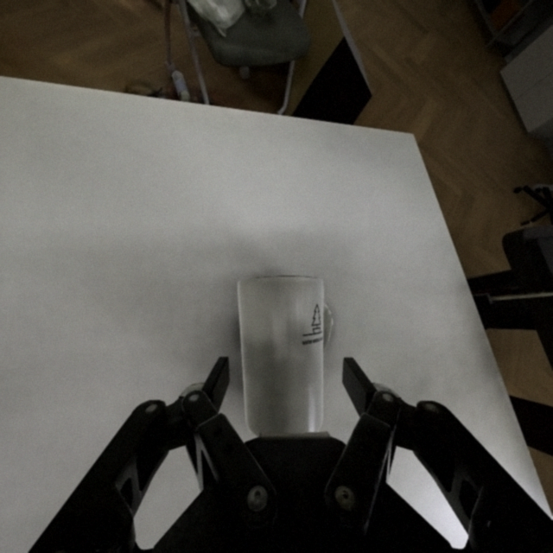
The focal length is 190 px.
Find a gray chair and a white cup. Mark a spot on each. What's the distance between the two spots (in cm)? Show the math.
Gray chair: pixel (248, 33), depth: about 73.3 cm
White cup: pixel (295, 326), depth: about 14.9 cm
Offset across the image: about 98.2 cm
Depth offset = 73.3 - 14.9 = 58.4 cm
Total distance = sqrt(offset across the image^2 + depth offset^2) = sqrt(98.2^2 + 58.4^2) = 114.3 cm
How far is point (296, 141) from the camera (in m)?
0.298
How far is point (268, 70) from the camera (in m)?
1.314
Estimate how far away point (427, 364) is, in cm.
27.0
